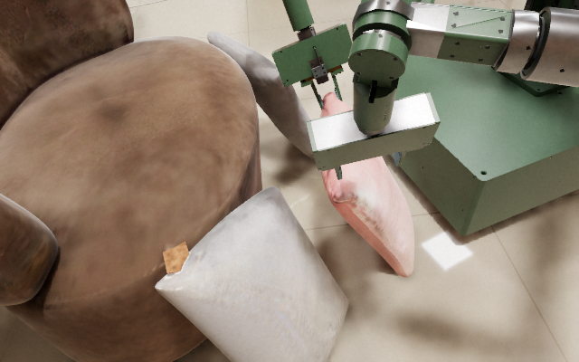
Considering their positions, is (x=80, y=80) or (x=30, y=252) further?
(x=80, y=80)

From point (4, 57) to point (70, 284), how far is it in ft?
1.995

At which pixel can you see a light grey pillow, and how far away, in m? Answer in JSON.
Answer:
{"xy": [229, 273], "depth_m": 0.594}

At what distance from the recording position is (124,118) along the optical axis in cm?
78.8

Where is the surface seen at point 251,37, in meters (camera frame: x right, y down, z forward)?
(-0.177, -0.659, 1.882)

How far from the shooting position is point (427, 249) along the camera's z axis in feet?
3.349

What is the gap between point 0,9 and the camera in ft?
2.946

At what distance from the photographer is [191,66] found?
0.901 metres

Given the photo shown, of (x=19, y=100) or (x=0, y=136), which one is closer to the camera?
(x=0, y=136)

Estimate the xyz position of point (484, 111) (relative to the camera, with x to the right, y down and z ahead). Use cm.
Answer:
(47.2, -16.8, 99.2)

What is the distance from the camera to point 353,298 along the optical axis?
947 mm

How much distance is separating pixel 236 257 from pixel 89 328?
259 millimetres

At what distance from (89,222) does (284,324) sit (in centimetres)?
34.5

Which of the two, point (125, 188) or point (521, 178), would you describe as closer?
point (125, 188)

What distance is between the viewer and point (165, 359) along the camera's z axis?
2.633ft

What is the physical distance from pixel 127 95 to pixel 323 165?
20.11 inches

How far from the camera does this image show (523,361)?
0.821m

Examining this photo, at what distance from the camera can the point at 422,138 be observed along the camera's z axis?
0.519 metres
